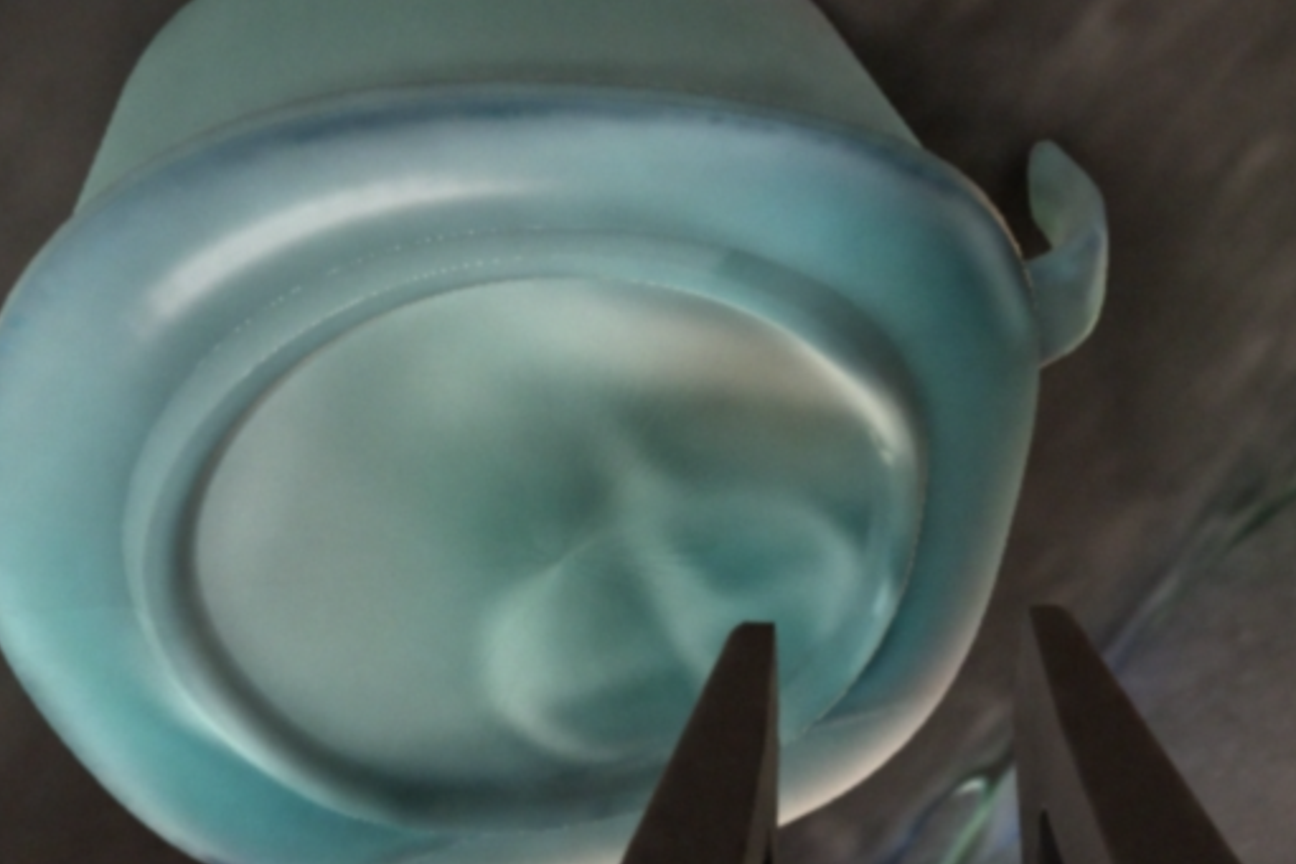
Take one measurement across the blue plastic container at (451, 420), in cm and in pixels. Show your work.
True size ≈ 13.9 cm
Edge pixels: (74, 209), (965, 655)
Size in the image = √((965 − 74)² + (655 − 209)²) = 996 px
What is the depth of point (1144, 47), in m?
0.256
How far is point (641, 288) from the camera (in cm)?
16.8
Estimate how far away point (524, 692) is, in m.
0.200
